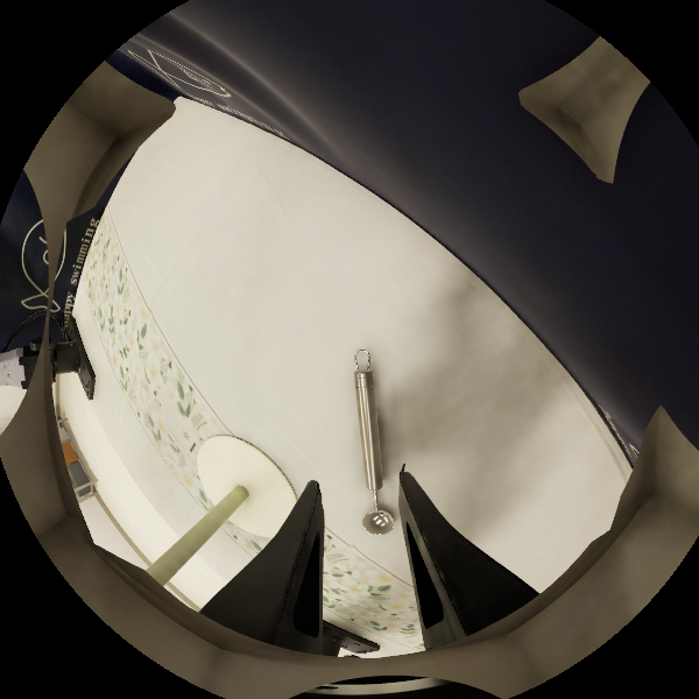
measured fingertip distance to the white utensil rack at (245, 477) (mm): 221
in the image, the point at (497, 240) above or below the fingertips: above
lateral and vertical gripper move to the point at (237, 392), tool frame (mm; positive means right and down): (-119, +51)
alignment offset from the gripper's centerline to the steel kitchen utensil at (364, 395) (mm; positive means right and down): (+6, +27)
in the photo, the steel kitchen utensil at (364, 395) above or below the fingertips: above
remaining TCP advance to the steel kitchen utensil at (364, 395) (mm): 104
